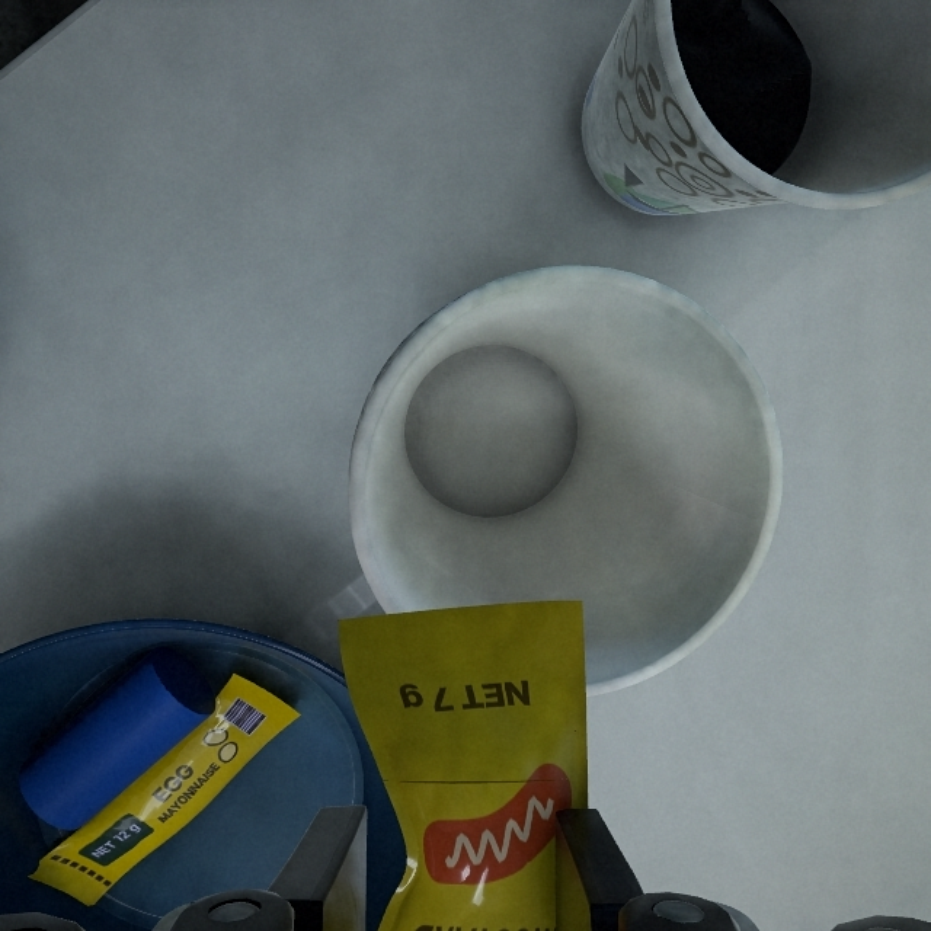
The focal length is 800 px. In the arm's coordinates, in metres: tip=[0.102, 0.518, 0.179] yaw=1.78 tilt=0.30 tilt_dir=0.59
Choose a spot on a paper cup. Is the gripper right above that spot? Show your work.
Paper cup: pixel (560, 409)
Going straight down, the gripper lands at: (407, 560)
Offset right in the picture ≈ 0.051 m
Offset up in the picture ≈ 0.058 m
Picture right, in the arm's axes = (cos(yaw), sin(yaw)) = (cos(1.78), sin(1.78)) = (-0.208, 0.978)
Picture up, in the arm's axes = (-sin(yaw), cos(yaw)) = (-0.978, -0.208)
Move = offset right × picture right + offset up × picture up = 0.051 × (-0.208, 0.978) + 0.058 × (-0.978, -0.208) = (-0.067, 0.038) m
New position = tip + move = (0.102, 0.518) + (-0.067, 0.038) = (0.035, 0.556) m
Length of the move = √((-0.067)² + 0.038²) = 0.077 m
Lined up (within 0.02 m)? 0.077 ≥ 0.02, so no
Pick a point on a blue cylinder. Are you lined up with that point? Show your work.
Blue cylinder: pixel (173, 688)
Going straight down, the gripper lands at: (407, 560)
Offset right in the picture ≈ -0.078 m
Offset up in the picture ≈ -0.032 m
Picture right, in the arm's axes = (cos(yaw), sin(yaw)) = (cos(1.78), sin(1.78)) = (-0.208, 0.978)
Picture up, in the arm's axes = (-sin(yaw), cos(yaw)) = (-0.978, -0.208)
Move = offset right × picture right + offset up × picture up = -0.078 × (-0.208, 0.978) + (-0.032) × (-0.978, -0.208) = (0.048, -0.070) m
New position = tip + move = (0.102, 0.518) + (0.048, -0.070) = (0.150, 0.448) m
Length of the move = √(0.048² + (-0.070)²) = 0.085 m
Lined up (within 0.02 m)? 0.085 ≥ 0.02, so no
